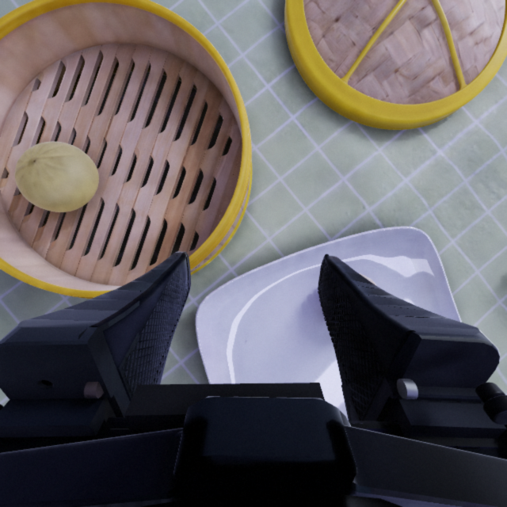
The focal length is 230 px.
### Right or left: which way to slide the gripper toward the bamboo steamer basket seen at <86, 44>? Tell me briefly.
From what I can see, left.

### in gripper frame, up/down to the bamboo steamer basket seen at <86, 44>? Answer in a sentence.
Move 12.0 cm up.

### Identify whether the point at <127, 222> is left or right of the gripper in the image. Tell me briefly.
Left, that's it.

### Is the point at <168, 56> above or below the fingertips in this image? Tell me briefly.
The point at <168, 56> appears above the fingertips in the image.

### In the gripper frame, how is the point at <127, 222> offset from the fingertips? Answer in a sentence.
The hand-frame displacement from the fingertips to the point at <127, 222> is 10.9 cm left, 1.1 cm down and 8.8 cm forward.

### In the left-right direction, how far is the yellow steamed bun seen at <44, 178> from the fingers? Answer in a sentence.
My estimate is 14.6 cm left.

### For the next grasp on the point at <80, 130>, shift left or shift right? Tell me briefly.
Left.

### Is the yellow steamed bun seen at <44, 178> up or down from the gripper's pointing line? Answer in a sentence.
For pointing at the yellow steamed bun seen at <44, 178>, the required vertical shift in the gripper frame is up.

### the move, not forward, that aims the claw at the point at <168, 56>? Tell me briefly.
7.4 cm left and 11.3 cm up in the gripper frame.

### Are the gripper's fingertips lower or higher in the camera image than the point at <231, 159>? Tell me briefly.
The gripper's fingertips are lower in the camera image.

